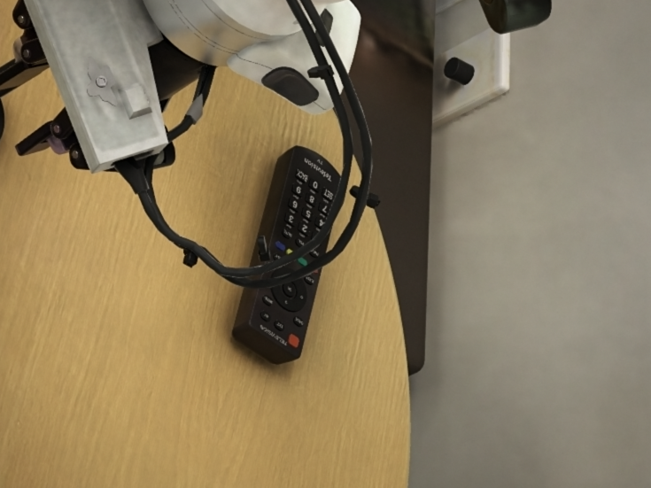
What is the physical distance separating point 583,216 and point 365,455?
500 millimetres

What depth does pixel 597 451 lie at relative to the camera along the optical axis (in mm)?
2496

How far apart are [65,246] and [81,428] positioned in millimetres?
122

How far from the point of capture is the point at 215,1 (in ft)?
5.247

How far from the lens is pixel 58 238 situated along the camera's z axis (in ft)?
6.723

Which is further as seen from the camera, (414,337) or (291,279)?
(414,337)

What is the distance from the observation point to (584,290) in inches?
101.34

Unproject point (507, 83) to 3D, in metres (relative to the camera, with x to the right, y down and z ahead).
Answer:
(0.155, -0.137, 2.736)

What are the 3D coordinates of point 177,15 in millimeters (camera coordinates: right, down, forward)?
(-75, -116, 1619)

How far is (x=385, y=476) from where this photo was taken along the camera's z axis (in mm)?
2178

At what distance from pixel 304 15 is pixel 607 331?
1.085 meters

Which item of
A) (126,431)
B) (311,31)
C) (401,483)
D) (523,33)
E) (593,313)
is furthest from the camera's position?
(523,33)

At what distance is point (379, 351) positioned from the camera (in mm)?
2215

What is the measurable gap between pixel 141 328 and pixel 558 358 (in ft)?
1.921

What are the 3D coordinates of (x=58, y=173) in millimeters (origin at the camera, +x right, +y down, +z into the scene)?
(-173, -46, 2068)

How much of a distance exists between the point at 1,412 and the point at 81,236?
0.492 ft

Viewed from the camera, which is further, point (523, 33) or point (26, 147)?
point (523, 33)

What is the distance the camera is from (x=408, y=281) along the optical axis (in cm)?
266.5

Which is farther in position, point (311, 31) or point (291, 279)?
point (291, 279)

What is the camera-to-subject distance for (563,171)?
8.679ft

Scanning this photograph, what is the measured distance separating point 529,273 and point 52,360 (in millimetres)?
711

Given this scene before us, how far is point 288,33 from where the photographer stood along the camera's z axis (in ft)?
5.318

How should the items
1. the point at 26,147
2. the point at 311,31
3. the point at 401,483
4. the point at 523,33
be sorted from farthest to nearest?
the point at 523,33 > the point at 401,483 > the point at 26,147 > the point at 311,31
